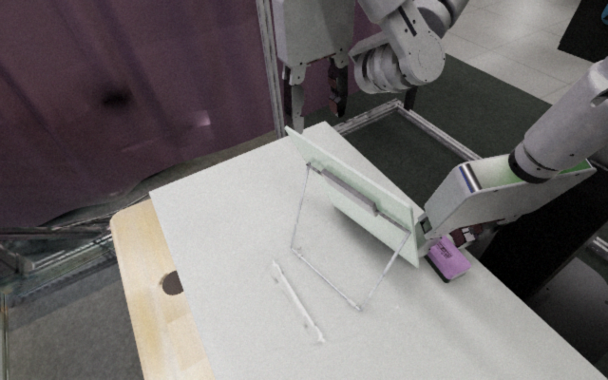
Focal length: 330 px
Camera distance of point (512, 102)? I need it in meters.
2.01 m.

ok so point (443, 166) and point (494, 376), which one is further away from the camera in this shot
Point (443, 166).

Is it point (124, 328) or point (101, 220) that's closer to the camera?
Point (124, 328).

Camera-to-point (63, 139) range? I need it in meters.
1.32 m.

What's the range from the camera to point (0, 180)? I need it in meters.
1.36 m.

